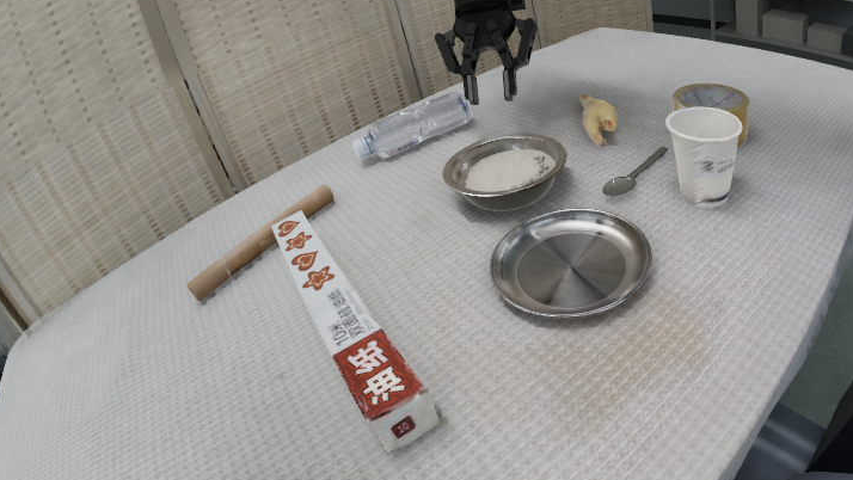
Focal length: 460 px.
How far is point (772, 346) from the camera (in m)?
0.27
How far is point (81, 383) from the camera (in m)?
0.38
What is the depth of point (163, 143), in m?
0.64
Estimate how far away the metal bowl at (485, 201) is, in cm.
48.3
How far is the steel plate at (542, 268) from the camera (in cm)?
40.2
